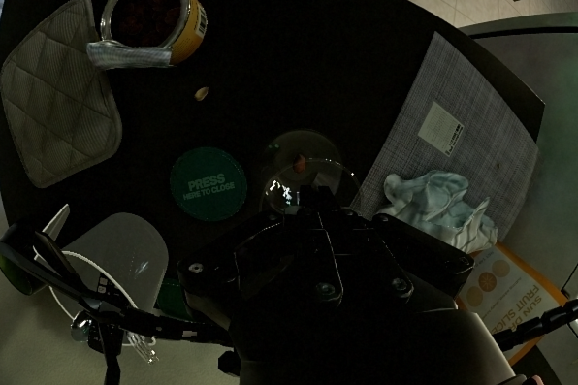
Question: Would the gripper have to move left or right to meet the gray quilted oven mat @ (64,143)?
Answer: Left

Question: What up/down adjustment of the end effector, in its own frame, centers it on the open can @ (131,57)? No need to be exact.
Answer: Up by 11 centimeters

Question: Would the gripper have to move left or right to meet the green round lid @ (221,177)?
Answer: Left

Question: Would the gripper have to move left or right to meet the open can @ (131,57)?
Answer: Left

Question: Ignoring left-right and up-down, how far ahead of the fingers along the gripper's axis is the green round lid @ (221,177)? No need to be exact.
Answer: 9 centimeters

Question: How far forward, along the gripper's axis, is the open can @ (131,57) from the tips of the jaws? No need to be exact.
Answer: 2 centimeters

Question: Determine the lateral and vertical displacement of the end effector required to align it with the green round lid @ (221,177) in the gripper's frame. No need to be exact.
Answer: Left by 8 centimeters, down by 2 centimeters

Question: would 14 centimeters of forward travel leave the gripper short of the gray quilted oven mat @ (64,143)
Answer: No

